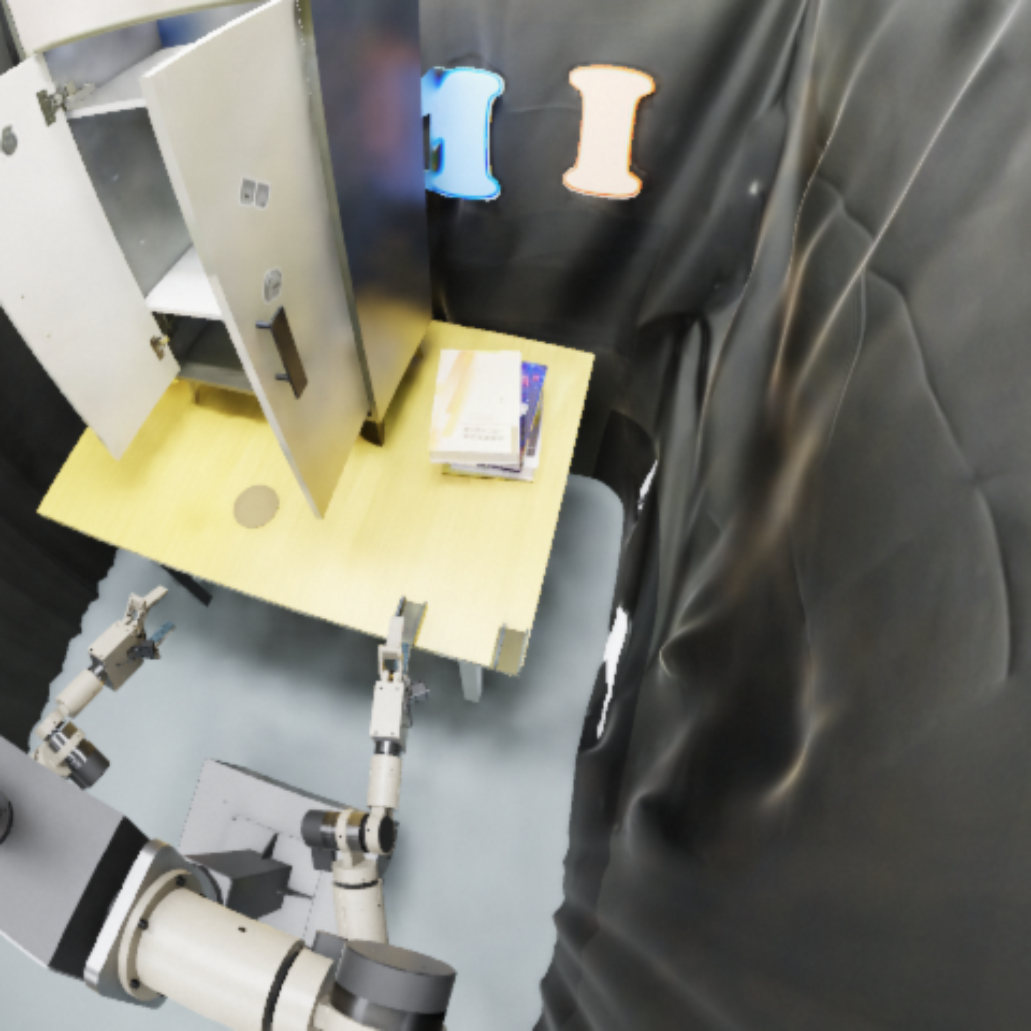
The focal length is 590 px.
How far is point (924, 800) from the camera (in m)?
0.352
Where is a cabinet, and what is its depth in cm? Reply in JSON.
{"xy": [162, 226], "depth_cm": 91.5}
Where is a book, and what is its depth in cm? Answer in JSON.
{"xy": [469, 389], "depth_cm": 112.1}
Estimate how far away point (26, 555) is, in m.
1.358
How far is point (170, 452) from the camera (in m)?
1.150
